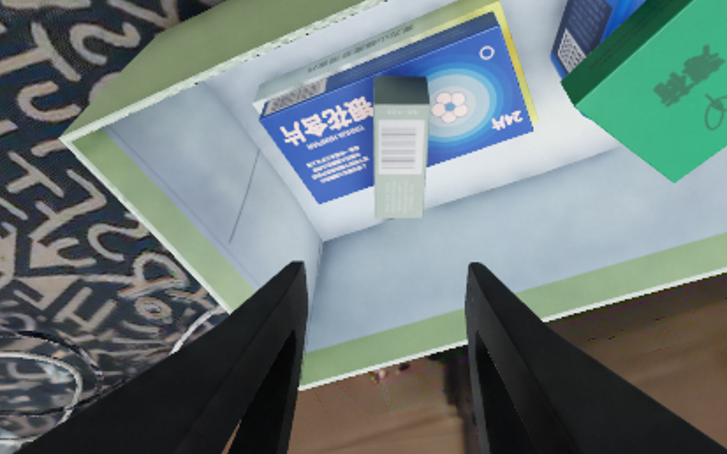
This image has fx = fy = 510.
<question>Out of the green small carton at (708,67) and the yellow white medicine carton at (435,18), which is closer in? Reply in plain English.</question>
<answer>It looks like the green small carton is nearer.</answer>
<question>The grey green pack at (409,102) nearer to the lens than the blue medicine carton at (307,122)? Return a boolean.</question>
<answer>True</answer>
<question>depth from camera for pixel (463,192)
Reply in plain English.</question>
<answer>Somewhere near 11.4 in.</answer>
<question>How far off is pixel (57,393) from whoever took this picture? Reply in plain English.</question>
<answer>Around 18.2 in.</answer>
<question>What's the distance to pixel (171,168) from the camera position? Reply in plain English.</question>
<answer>Looks like 8.0 in.</answer>
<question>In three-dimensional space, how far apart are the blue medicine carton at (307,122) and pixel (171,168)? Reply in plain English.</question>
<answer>2.2 in</answer>
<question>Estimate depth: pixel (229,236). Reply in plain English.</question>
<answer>Maybe 8.9 in.</answer>
